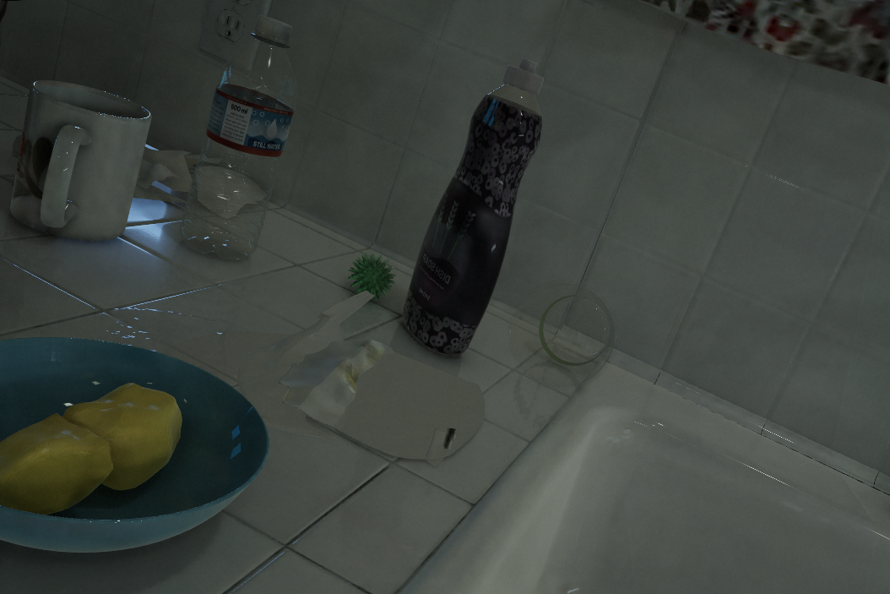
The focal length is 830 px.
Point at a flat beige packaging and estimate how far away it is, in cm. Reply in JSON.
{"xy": [351, 402], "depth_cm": 54.7}
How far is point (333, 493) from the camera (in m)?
0.449
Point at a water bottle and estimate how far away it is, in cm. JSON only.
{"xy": [250, 169], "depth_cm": 67.6}
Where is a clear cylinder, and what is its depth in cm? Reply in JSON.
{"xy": [542, 330], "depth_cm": 76.8}
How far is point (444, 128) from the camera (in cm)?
83.9
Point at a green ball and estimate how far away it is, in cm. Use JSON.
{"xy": [378, 276], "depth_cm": 72.7}
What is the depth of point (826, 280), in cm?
75.8
